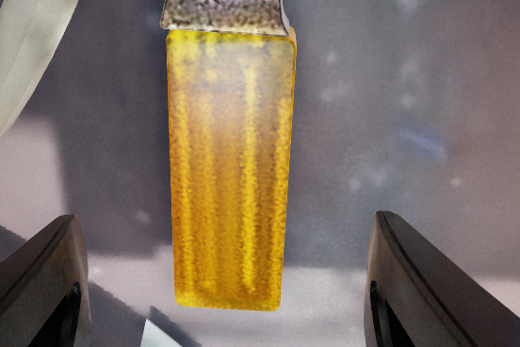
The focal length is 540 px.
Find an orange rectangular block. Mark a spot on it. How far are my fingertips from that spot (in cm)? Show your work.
Where the fingertips would meet: pixel (222, 242), depth ≈ 10.0 cm
Orange rectangular block: pixel (208, 148), depth ≈ 10.5 cm
Ahead = object depth - fingertip depth = 10.5 - 10.0 = 0.5 cm
Right of the fingertips ≈ -0.3 cm
Down from the fingertips ≈ -1.7 cm
Straight-line distance = √(ahead² + right² + down²) = √(0.5² + (-0.3)² + (-1.7)²) = 1.8 cm
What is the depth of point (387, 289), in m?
0.08
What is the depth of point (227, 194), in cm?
10.9
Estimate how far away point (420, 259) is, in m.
0.08
